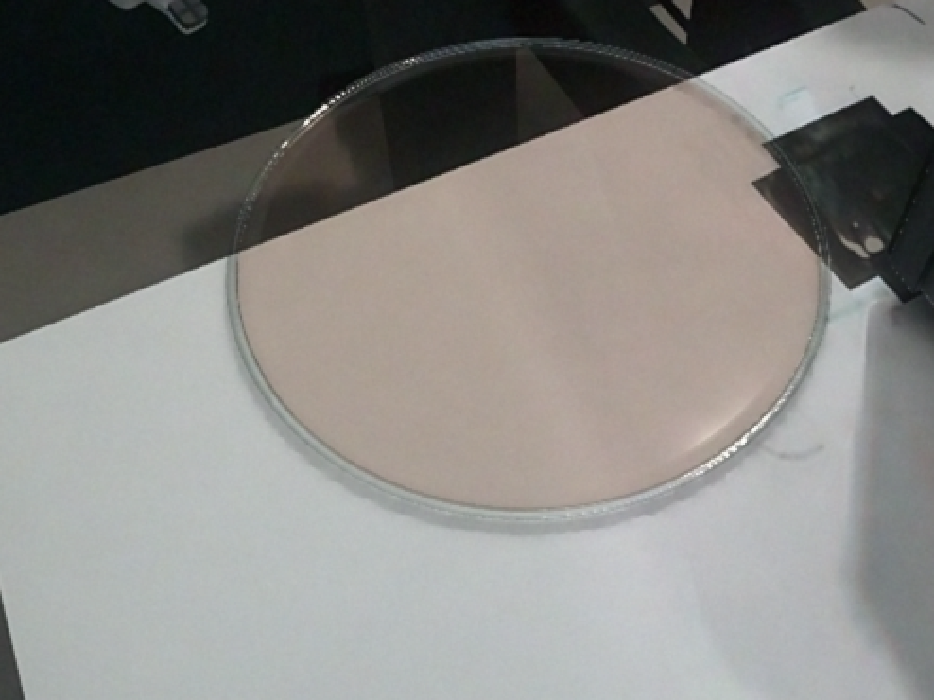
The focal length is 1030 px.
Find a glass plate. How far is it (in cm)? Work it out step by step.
Pixel: (464, 311)
Endpoints: (227, 279), (831, 279)
Size in pixels = 831 - 227 = 604 px
True size ≈ 36.0 cm
Distance = focal length × true size / size in pixels = 1030 × 36.0 / 604 = 61.4 cm
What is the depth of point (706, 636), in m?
0.49
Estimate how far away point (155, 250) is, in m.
1.56
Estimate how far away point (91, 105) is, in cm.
174.3
